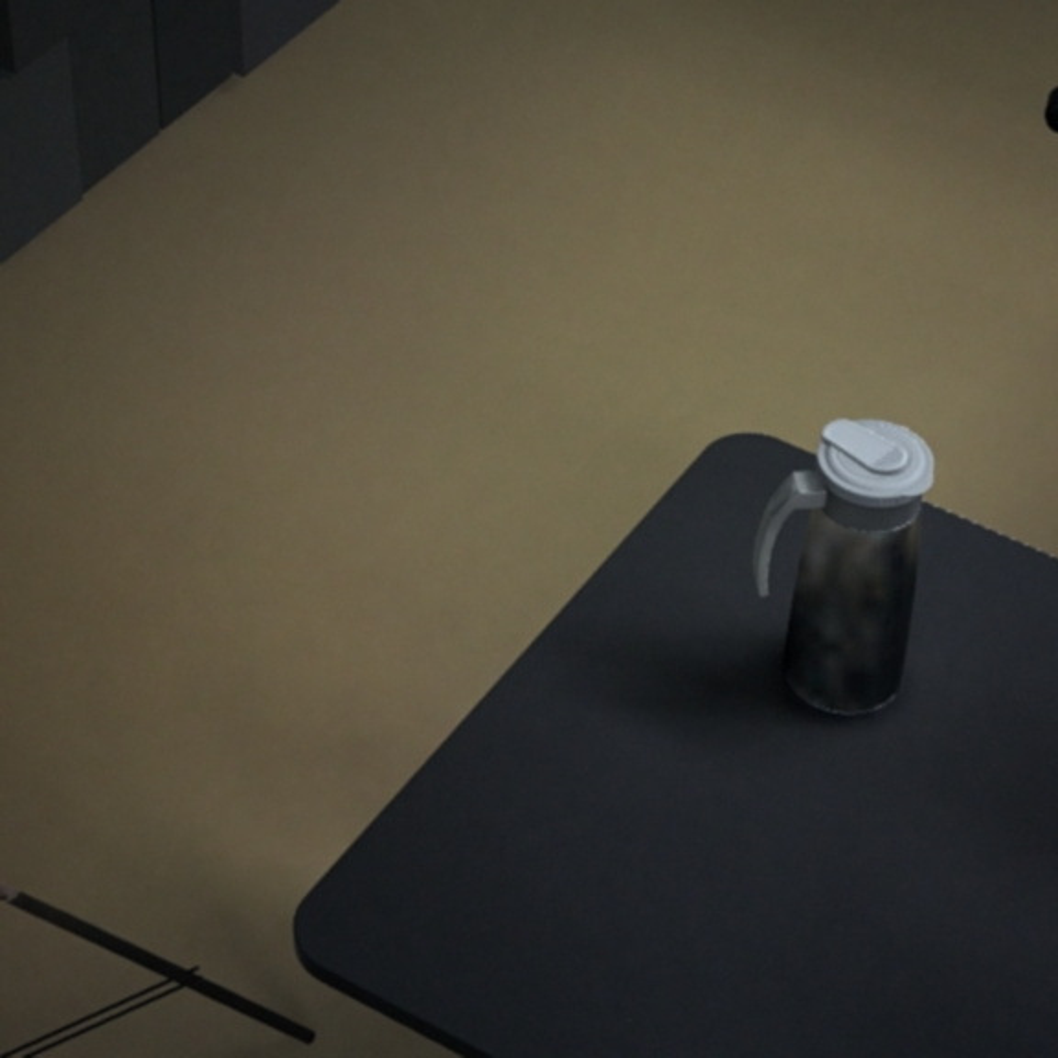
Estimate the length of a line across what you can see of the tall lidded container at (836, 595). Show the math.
Physical size ≈ 12.3 cm
Edges: (755, 584), (912, 606)
Size in the image = √((912 - 755)² + (606 - 584)²) = 159 px
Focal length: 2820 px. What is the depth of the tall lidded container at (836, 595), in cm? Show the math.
Depth = focal length × physical size / size in the image = 2820 × 12.3 / 159 = 218.2 cm
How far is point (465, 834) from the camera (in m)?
2.103
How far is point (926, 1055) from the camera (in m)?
1.987
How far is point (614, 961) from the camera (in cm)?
202.7
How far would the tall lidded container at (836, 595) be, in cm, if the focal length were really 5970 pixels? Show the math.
Depth = focal length × physical size / size in the image = 5970 × 12.3 / 159 = 461.8 cm
